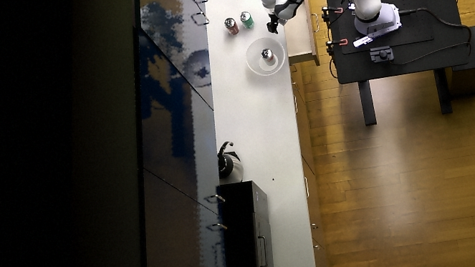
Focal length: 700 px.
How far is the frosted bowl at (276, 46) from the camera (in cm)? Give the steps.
True span ≈ 19.6 cm
Edge pixels: (245, 56), (284, 56)
Span in pixels = 284 - 245 = 39 px
Distance = focal length * true span / span in pixels = 700 * 19.6 / 39 = 351.8 cm
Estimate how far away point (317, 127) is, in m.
4.273
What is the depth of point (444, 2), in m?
3.506
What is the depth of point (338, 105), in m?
4.299
